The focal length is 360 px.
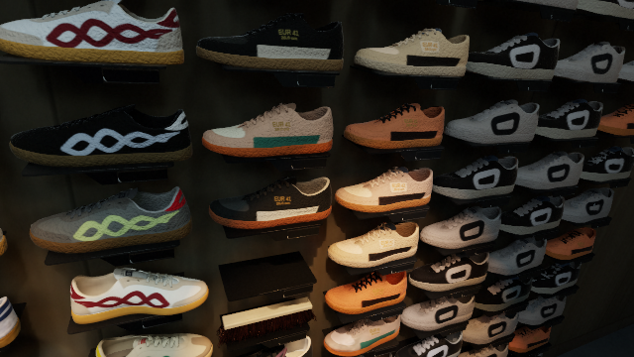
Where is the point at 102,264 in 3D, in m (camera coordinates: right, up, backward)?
(-0.464, -0.185, -0.774)

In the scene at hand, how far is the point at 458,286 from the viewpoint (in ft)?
3.746

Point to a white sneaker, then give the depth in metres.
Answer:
[107, 297], 0.684 metres

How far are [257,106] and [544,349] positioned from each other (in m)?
1.676

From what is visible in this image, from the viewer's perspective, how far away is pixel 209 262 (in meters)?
0.878

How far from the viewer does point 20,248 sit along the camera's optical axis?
2.285 feet

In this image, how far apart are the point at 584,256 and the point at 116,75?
5.428ft

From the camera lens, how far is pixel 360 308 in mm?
995

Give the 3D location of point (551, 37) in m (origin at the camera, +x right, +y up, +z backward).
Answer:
(0.671, 0.404, -1.024)

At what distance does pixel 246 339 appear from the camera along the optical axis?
2.915ft

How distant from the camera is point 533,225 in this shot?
3.839ft

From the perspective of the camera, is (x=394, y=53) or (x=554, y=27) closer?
(x=394, y=53)

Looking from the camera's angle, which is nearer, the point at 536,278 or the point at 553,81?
the point at 553,81

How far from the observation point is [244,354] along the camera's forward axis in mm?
1047

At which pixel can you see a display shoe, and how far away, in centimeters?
[50,145], 55.8 centimeters

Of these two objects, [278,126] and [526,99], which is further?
[526,99]

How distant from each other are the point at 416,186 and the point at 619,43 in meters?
0.898

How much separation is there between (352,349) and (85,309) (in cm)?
70.2

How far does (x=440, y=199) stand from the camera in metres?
1.117
